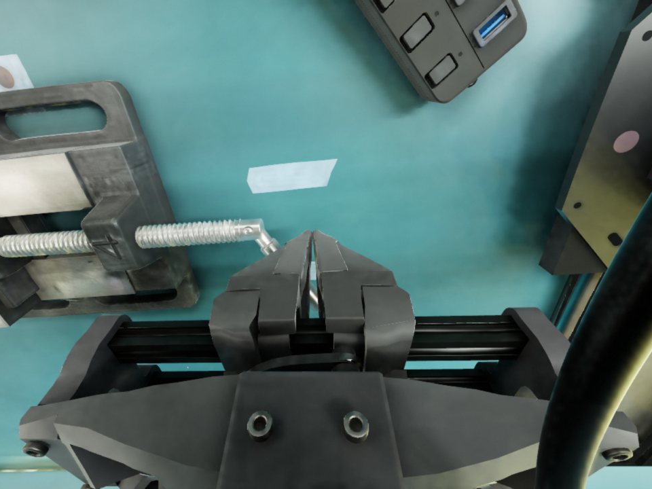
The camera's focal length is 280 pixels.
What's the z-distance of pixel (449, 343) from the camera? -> 8.8 centimeters
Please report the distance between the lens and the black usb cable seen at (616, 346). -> 2.1 centimeters
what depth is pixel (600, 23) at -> 15.6 centimeters
